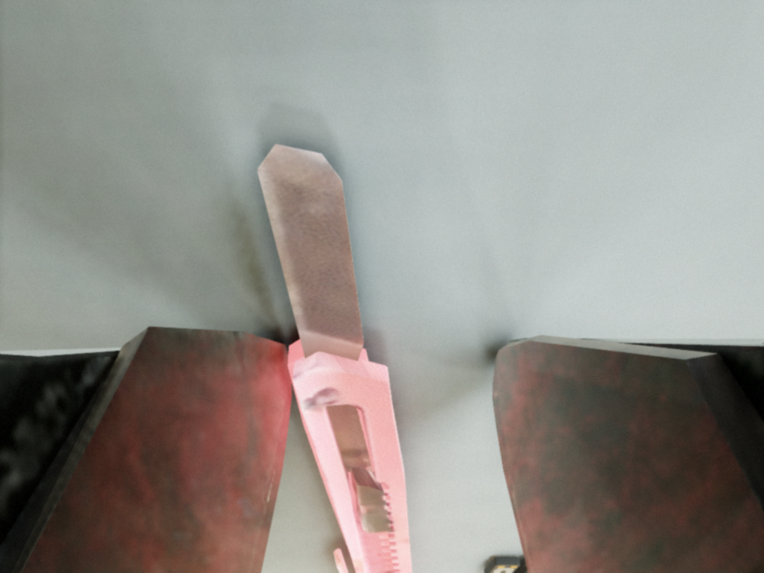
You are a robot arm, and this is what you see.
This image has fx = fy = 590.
What is the remaining forward travel for the fingers to reach the surface at column 354, row 547 in mm?
Answer: Roughly 7 millimetres.
fingertips to the surface at column 372, row 559, forward component along the gripper's axis only in mm?
Answer: The surface at column 372, row 559 is 14 millimetres ahead.
Is the surface at column 400, row 536 inside 40 millimetres of the manipulator's finger tips?
Answer: no
